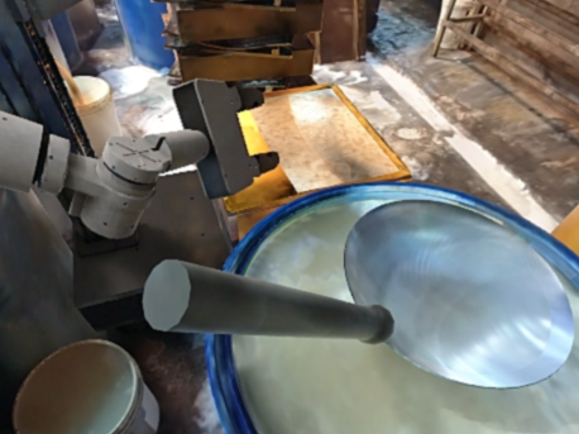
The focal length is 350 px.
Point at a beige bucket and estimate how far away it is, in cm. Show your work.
Location: (54, 410)
Opposite edges: (16, 395), (159, 407)
Span in pixels = sqrt((159 - 16)**2 + (407 - 395)**2) = 144 px
Real span ~ 41.3 cm
Distance from the camera = focal length * real span / span in pixels = 350 * 41.3 / 144 = 100.4 cm
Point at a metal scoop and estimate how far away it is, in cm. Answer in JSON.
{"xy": [398, 282], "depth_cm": 51.4}
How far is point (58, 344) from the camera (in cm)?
111.2
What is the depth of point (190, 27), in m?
1.285
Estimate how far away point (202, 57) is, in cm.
137.3
